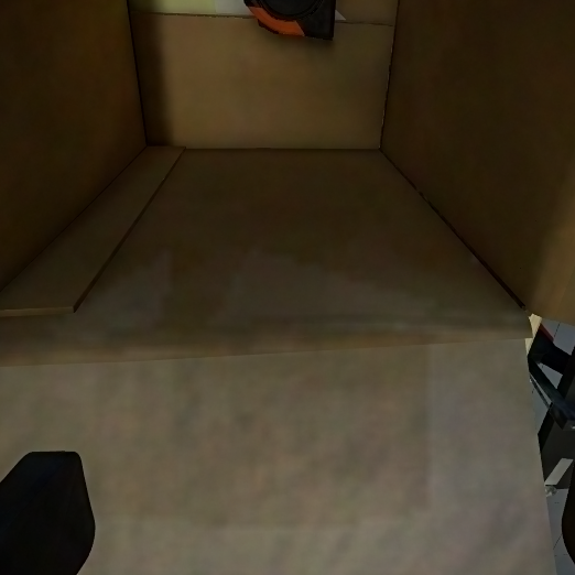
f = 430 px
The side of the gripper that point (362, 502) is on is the right.
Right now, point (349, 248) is 13.0 centimeters from the gripper tips.
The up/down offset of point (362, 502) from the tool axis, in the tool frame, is 6.1 centimeters down.
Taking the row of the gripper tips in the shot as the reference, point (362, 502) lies below it.
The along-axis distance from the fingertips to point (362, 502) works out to 4.0 centimeters.
